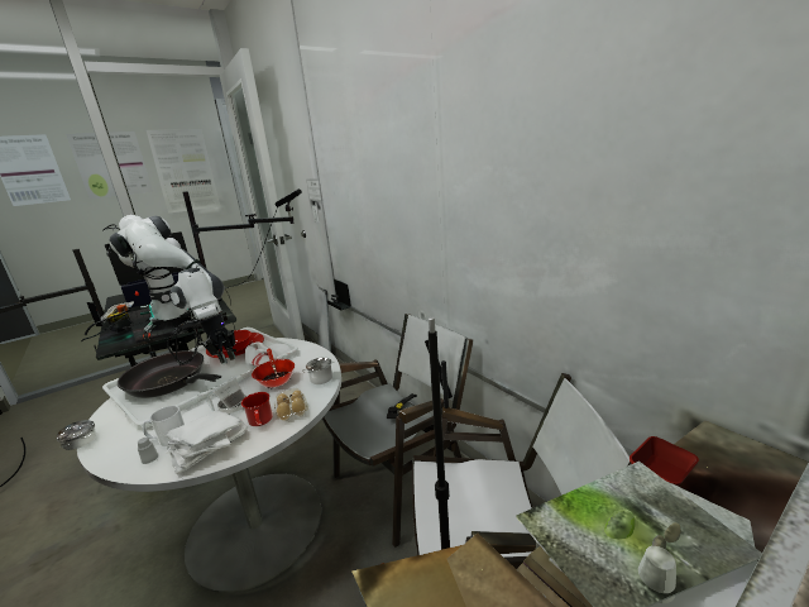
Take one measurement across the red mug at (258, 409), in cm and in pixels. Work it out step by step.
Physical span ≈ 11.5 cm
Edges: (253, 393), (263, 424)
Span in pixels = √((263 − 253)² + (424 − 393)²) = 33 px
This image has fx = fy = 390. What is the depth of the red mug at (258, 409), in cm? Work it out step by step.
Distance from the camera = focal length × physical span ÷ span in pixels = 390 × 11.5 ÷ 33 = 135.9 cm
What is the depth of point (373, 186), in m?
2.048
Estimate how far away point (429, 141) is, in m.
1.618
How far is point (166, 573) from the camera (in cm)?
159.1
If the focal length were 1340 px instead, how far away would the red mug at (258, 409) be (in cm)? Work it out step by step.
Distance from the camera = focal length × physical span ÷ span in pixels = 1340 × 11.5 ÷ 33 = 467.0 cm
